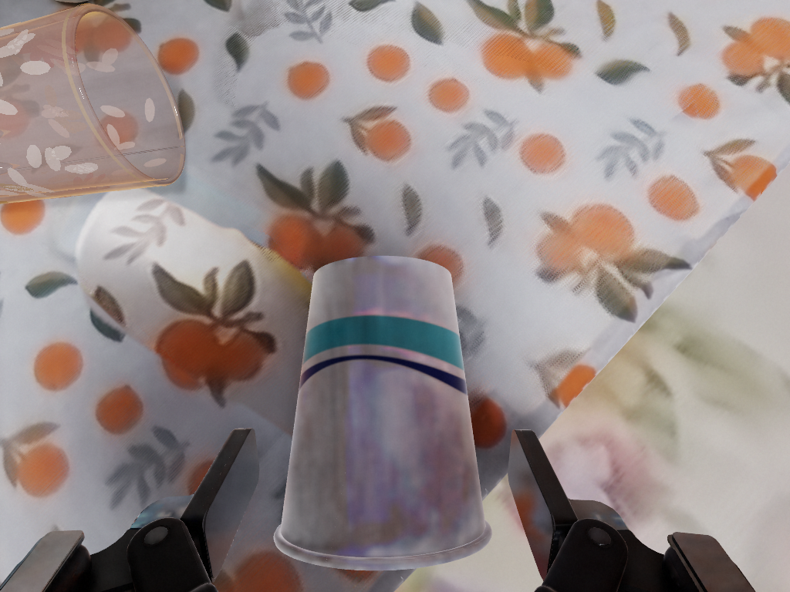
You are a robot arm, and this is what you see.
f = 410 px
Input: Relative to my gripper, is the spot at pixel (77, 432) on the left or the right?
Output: It's left for the spot at pixel (77, 432).
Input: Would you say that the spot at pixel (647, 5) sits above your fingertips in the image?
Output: Yes.
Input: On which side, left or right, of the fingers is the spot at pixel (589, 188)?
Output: Right!
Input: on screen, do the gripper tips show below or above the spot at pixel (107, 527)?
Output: The gripper tips appear above the spot at pixel (107, 527) in the picture.
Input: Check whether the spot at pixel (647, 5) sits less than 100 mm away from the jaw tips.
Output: no
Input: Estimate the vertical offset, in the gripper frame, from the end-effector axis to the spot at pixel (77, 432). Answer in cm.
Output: The gripper should go 1.7 cm down.
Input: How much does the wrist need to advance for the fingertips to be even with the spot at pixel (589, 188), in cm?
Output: Roughly 7.1 cm ahead of the tips.
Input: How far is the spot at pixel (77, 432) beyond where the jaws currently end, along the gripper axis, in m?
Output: About 0.019 m, forward only.
